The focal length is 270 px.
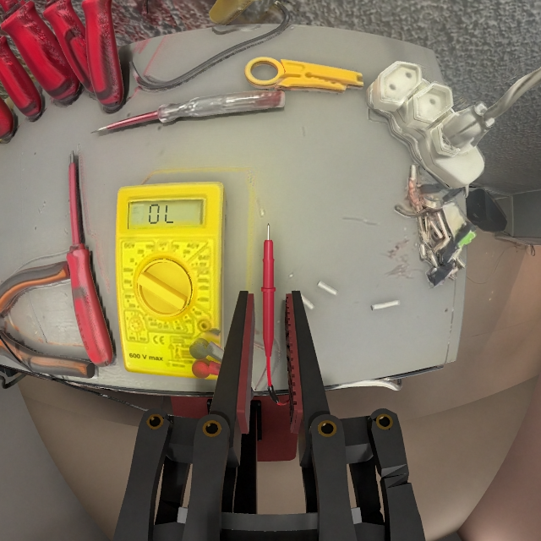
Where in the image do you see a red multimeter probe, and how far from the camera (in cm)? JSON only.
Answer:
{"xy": [268, 294], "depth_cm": 17.4}

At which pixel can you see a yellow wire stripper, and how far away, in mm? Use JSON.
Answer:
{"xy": [302, 73], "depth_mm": 157}

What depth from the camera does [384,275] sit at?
0.603 ft

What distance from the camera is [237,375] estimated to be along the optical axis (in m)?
0.096

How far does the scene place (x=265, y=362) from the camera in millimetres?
187

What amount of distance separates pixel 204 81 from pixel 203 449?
0.218 meters

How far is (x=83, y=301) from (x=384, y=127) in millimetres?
255

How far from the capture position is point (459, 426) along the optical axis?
99.5cm

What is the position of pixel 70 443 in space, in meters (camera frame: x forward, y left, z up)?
(0.918, 1.048, -0.906)

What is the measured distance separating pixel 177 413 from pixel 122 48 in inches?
41.00

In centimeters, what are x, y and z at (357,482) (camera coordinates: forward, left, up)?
(7.7, -3.3, -8.1)

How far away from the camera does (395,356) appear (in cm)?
19.2

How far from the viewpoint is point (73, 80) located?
13.5cm

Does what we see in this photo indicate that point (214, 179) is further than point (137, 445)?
Yes

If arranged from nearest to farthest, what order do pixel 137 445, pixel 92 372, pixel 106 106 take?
1. pixel 137 445
2. pixel 106 106
3. pixel 92 372

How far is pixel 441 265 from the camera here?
18.5 centimetres

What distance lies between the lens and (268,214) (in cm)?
17.5

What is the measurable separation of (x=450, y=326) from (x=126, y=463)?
4.749 feet

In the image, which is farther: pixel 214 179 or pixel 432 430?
pixel 432 430

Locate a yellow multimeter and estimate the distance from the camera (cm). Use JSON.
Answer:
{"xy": [187, 278], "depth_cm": 15.5}
